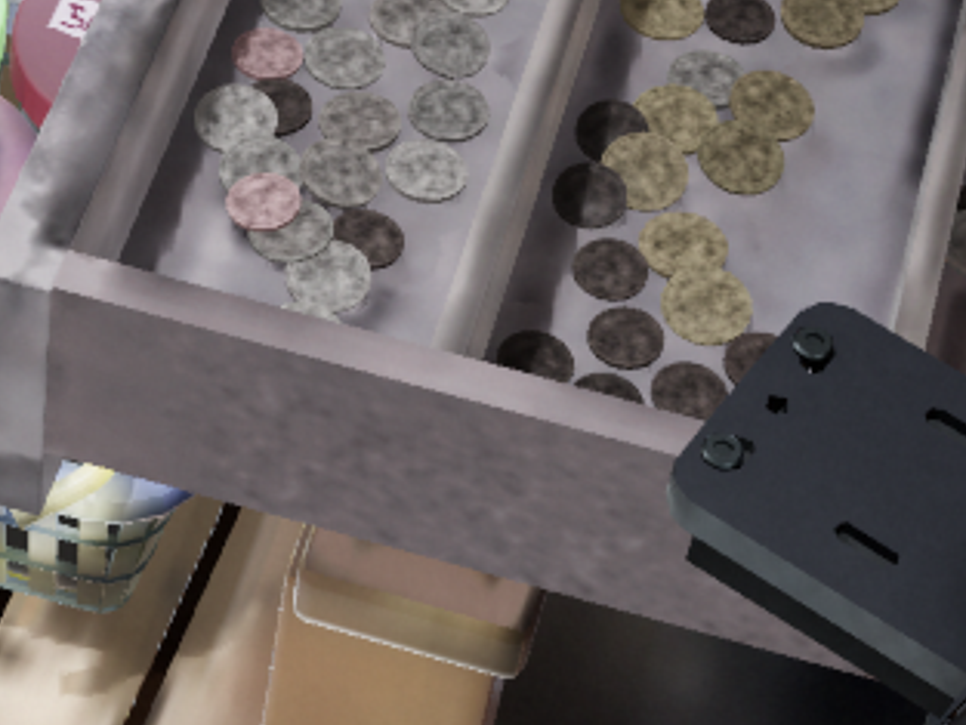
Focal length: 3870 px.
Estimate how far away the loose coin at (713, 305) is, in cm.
105.2
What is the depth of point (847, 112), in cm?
112.1
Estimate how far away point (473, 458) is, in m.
0.971
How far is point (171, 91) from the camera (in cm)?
106.3
